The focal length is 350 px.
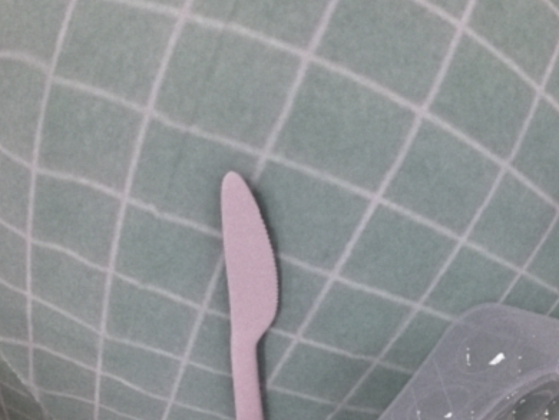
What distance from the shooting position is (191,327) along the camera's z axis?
16.1 centimetres

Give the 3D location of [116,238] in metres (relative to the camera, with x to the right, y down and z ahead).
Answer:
(-0.071, 0.012, 0.142)

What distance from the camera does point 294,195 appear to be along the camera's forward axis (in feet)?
0.45

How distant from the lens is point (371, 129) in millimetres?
126

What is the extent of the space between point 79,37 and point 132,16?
24mm

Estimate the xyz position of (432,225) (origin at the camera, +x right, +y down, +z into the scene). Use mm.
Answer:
(66, 6, 141)

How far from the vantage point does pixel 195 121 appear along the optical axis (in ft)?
0.41

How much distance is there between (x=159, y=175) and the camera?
0.13m

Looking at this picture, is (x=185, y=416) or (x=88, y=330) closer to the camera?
(x=88, y=330)

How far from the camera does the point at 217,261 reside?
5.78 inches

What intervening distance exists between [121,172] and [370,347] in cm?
14.5

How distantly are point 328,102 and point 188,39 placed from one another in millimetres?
56

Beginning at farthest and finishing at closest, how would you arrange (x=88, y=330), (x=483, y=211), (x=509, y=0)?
(x=88, y=330)
(x=483, y=211)
(x=509, y=0)

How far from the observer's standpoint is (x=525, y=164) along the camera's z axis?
0.13m

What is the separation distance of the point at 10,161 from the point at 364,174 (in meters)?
0.16

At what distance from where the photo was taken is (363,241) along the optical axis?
14.4 centimetres
